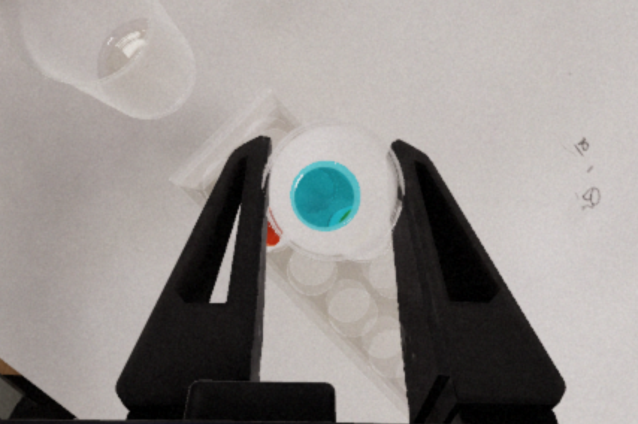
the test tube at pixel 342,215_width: 3.0 cm
